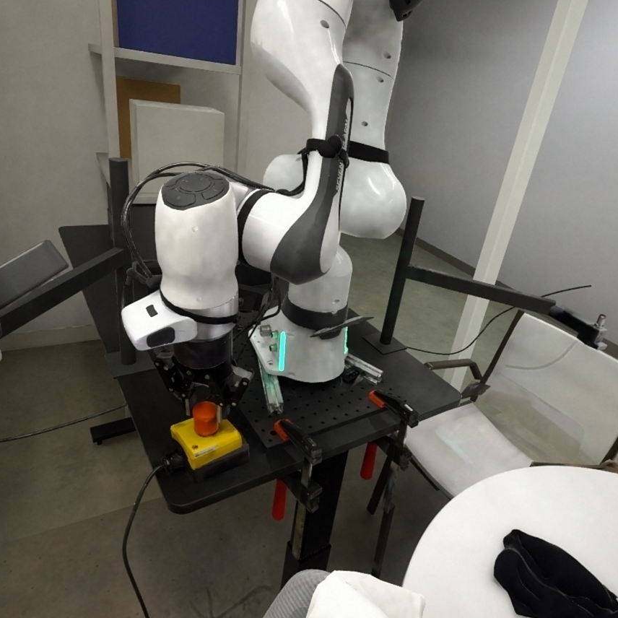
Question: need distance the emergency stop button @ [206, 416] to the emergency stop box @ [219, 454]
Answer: 6 cm

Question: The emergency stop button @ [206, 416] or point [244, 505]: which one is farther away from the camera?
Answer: point [244, 505]

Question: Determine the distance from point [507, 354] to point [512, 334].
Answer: 7 cm

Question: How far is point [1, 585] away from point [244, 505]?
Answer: 69 cm

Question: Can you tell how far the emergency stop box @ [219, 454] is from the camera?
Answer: 67 cm

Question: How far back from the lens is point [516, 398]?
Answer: 149 cm

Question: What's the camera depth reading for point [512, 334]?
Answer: 149 cm

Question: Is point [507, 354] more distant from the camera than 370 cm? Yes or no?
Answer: no

